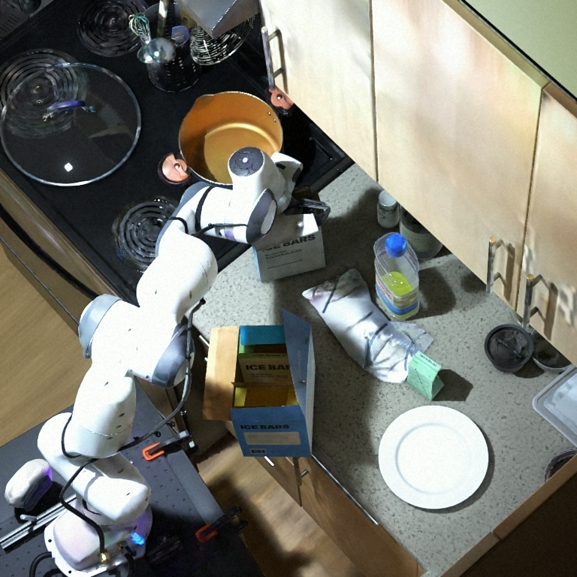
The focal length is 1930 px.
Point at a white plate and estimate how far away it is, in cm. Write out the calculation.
Location: (454, 452)
Edge pixels: (378, 457), (488, 457)
Apparent span = 488 - 378 = 110 px
True span ≈ 22.2 cm
Distance = focal length × true span / apparent span = 1930 × 22.2 / 110 = 389.5 cm
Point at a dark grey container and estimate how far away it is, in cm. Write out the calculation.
Location: (511, 342)
Edge pixels: (491, 330), (524, 363)
Apparent span = √((524 - 491)² + (363 - 330)²) = 47 px
True span ≈ 10.0 cm
Distance = focal length × true span / apparent span = 1930 × 10.0 / 47 = 410.6 cm
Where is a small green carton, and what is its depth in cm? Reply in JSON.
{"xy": [429, 379], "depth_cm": 390.5}
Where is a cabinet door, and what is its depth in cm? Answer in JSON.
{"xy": [457, 188], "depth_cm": 325.8}
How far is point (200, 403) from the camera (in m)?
4.633
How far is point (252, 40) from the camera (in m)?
4.135
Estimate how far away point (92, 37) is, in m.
4.356
